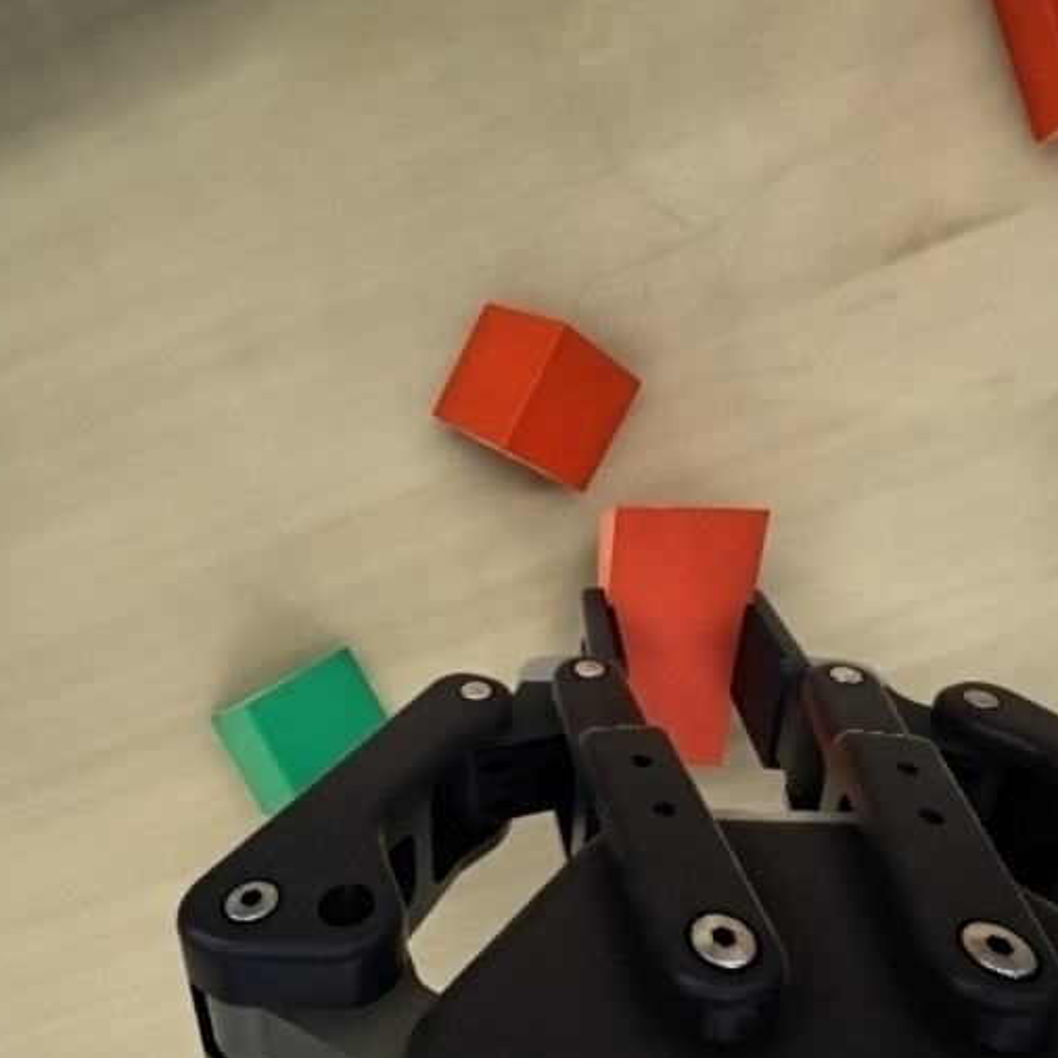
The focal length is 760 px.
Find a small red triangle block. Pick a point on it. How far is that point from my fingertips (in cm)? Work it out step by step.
Where the fingertips would meet: pixel (667, 626), depth: about 16.9 cm
Small red triangle block: pixel (513, 354), depth: about 16.5 cm
Forward = object depth - fingertip depth = 16.5 - 16.9 = -0.4 cm
Right of the fingertips: about -3.4 cm
Down from the fingertips: about -5.9 cm
Total distance = sqrt(forward^2 + right^2 + down^2) = sqrt((-0.4)^2 + (-3.4)^2 + (-5.9)^2) = 6.8 cm
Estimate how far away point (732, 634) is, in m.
0.16
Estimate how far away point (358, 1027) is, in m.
0.07
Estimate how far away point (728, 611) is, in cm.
15.4
